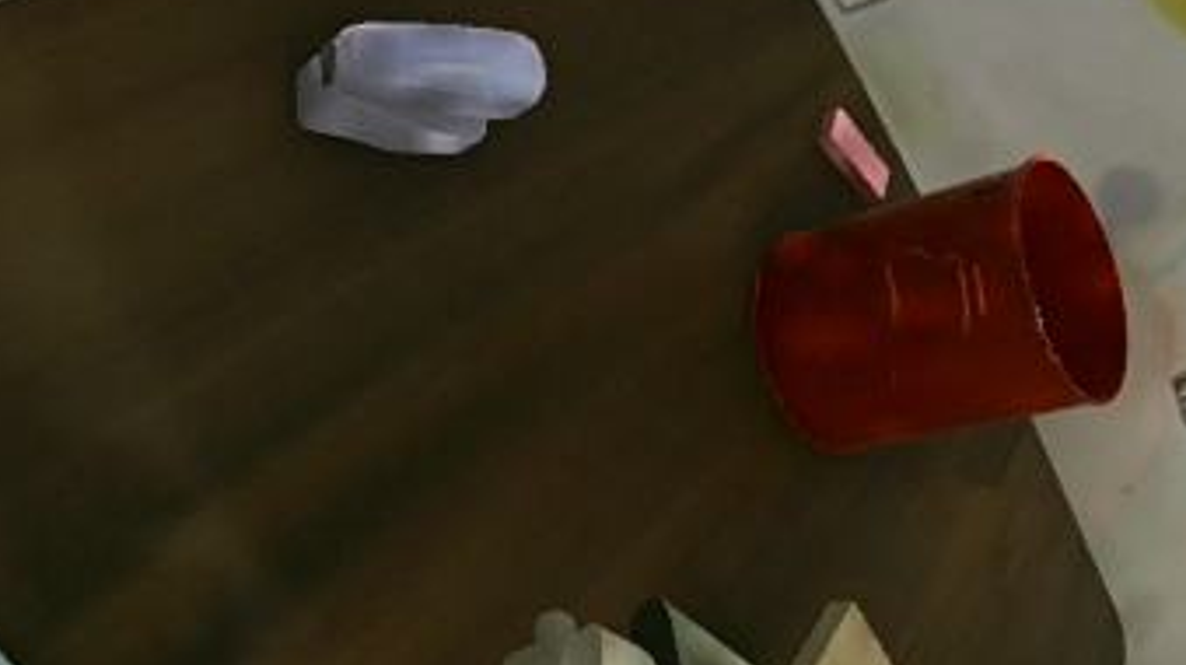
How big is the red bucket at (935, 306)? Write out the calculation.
Actual span ≈ 15.3 cm
Opposite edges: (762, 375), (1115, 266)
Span in the image = √((1115 - 762)² + (375 - 266)²) = 369 px
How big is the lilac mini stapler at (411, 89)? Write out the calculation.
Actual span ≈ 7.3 cm
Opposite edges: (298, 89), (542, 89)
Span in the image = 542 - 298 = 244 px
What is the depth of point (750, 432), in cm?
43.0
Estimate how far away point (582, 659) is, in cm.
9.6
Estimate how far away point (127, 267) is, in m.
0.26
